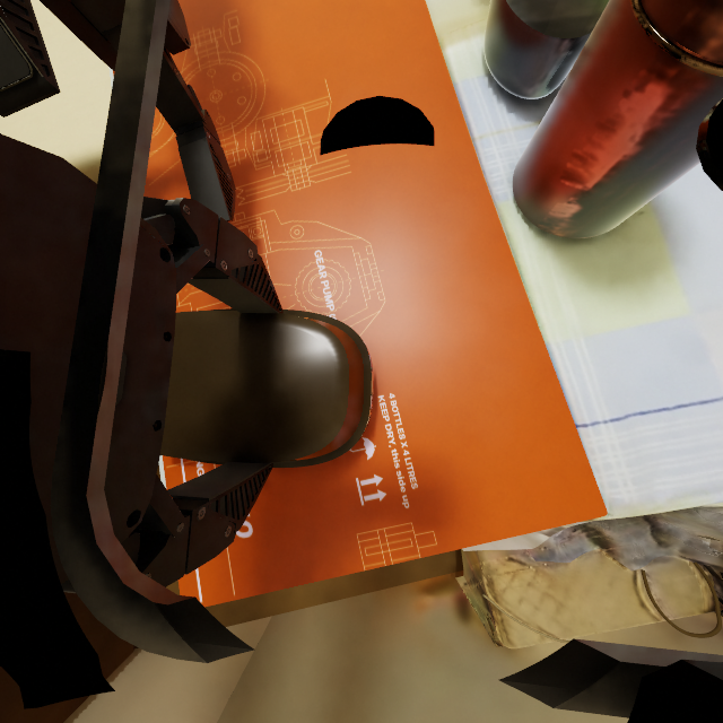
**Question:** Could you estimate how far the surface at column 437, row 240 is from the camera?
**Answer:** Roughly 25.9 cm

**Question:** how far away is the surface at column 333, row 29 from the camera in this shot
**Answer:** Roughly 30.0 cm

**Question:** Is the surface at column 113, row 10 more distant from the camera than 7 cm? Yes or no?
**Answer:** Yes

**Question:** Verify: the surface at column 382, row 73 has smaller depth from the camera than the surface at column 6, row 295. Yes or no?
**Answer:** No

